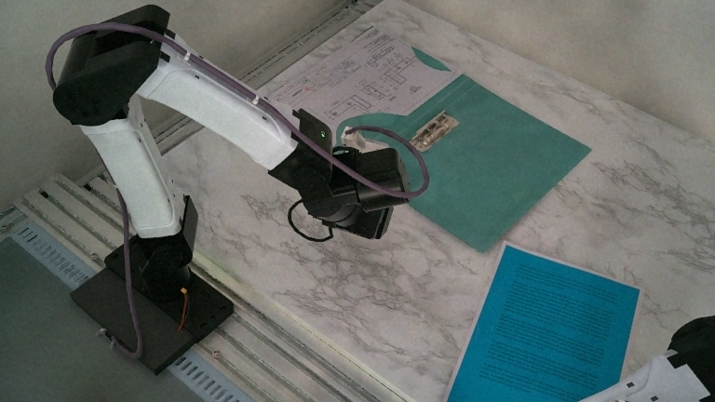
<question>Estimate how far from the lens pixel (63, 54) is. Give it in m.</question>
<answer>1.20</answer>
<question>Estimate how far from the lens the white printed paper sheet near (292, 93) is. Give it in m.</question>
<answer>1.43</answer>
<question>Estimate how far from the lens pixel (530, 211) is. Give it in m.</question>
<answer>1.26</answer>
